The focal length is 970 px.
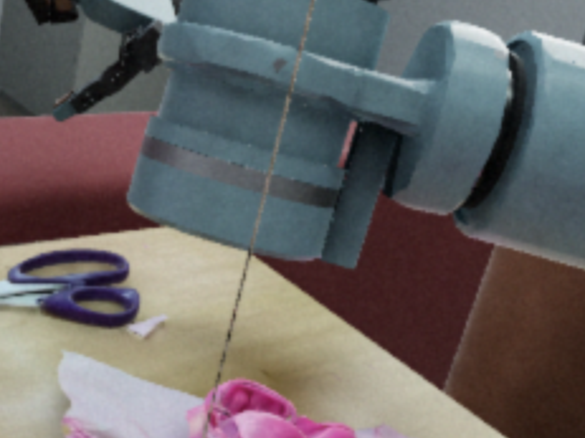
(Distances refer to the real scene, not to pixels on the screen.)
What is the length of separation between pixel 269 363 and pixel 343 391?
4.6 centimetres

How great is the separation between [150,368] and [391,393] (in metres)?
0.15

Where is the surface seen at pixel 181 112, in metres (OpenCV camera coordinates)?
(-0.032, -0.031, 0.279)

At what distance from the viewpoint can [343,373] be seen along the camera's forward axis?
0.61 meters

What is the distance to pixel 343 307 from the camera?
4.792ft

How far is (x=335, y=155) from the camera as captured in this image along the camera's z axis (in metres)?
0.29

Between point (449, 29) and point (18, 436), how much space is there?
1.011 feet

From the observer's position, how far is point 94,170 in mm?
1057

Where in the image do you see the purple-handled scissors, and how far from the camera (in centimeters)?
[64, 305], 58.0 centimeters

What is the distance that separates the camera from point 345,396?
59.0 cm

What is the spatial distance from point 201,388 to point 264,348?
69 mm

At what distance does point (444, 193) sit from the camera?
290 mm

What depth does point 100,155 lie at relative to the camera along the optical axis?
1.10 m

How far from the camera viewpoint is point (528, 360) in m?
0.77

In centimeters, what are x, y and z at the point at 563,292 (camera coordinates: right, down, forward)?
(19.5, 5.2, 74.4)
